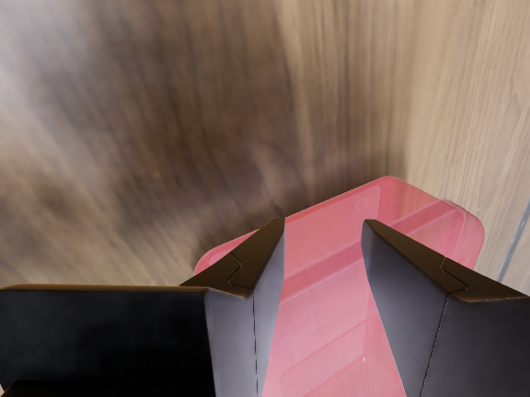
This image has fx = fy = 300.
**Question:** Is the tool tip closer to point (484, 179) or point (336, 139)? Tell me briefly.
**Answer:** My pick is point (336, 139).

**Question:** Forward gap along the approach axis between gripper tips and point (429, 167) in m? Round it. Tell me briefly.
**Answer:** Estimated 0.08 m.

**Question:** Would you need to slide right to line up with point (429, 167)?
**Answer:** yes

